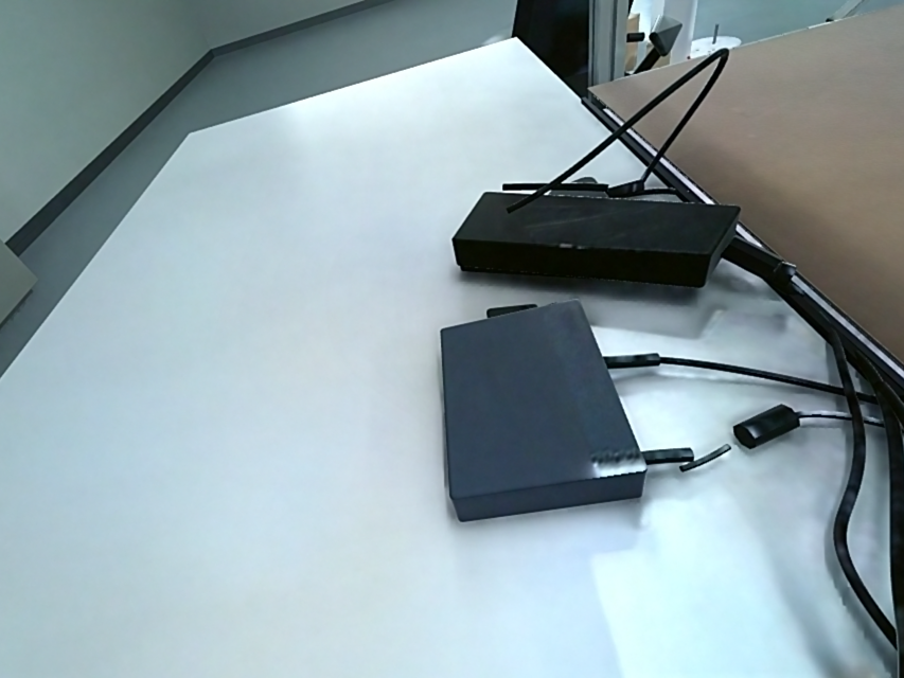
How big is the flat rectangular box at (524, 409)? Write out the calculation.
Real size ≈ 10.7 cm
Endpoints: (445, 420), (618, 397)
Size in the image = √((618 − 445)² + (420 − 397)²) = 175 px
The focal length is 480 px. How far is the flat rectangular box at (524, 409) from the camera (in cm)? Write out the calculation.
Depth = focal length × real size ÷ size in the image = 480 × 10.7 ÷ 175 = 29.3 cm
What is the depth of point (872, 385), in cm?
28.2
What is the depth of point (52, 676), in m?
0.289
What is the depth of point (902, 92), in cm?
48.7
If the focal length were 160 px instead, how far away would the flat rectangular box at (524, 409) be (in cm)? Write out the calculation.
Depth = focal length × real size ÷ size in the image = 160 × 10.7 ÷ 175 = 9.8 cm
